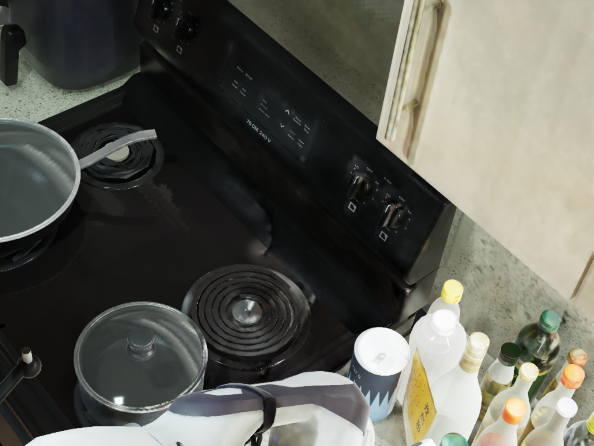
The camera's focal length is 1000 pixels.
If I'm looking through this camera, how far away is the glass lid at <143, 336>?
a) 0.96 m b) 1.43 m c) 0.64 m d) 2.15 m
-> b
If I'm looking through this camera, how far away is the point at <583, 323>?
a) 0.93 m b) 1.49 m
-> b
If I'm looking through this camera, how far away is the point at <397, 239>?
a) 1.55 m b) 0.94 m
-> a
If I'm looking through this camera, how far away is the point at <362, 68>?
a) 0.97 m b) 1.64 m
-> b
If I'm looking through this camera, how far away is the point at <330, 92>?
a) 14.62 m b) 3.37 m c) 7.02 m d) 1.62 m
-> d
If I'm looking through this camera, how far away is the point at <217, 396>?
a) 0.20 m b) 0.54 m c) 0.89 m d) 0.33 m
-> c
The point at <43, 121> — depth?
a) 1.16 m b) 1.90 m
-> b
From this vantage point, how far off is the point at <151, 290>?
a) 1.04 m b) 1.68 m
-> b
